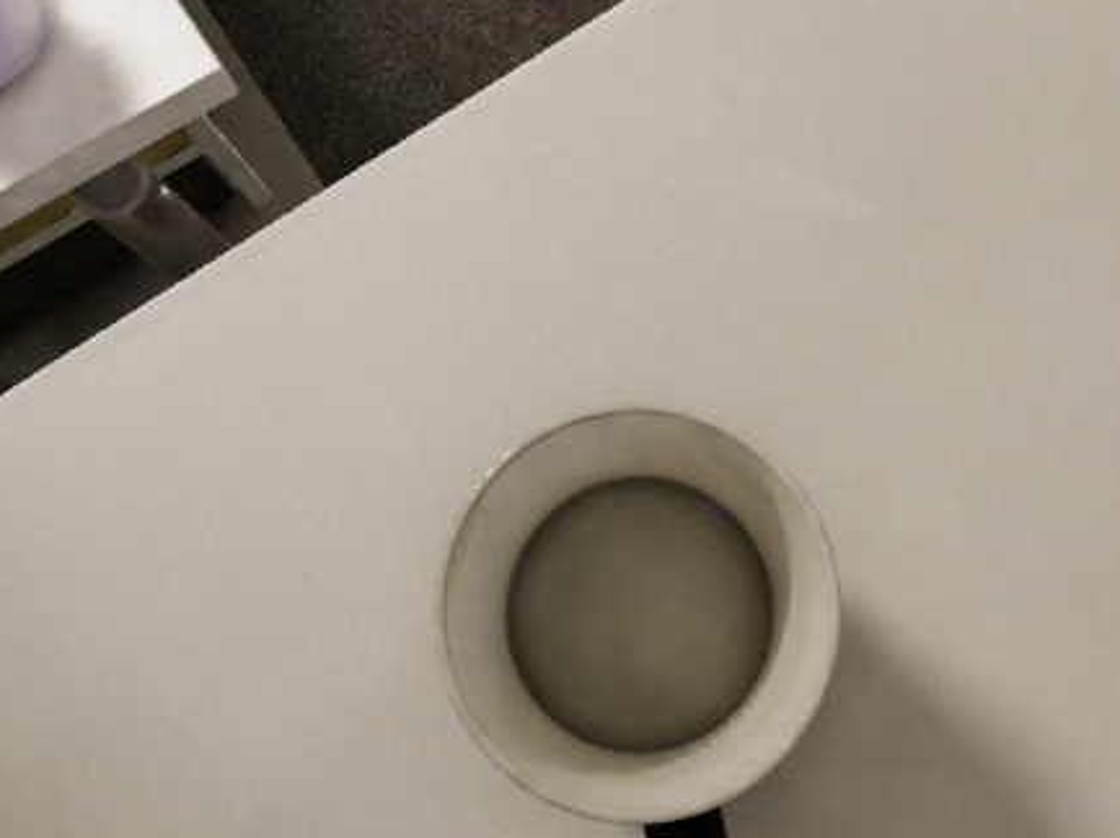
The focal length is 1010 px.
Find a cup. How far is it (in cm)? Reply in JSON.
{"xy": [666, 637], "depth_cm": 29.4}
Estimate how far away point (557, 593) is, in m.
0.297
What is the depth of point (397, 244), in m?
0.341
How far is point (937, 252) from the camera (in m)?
0.342
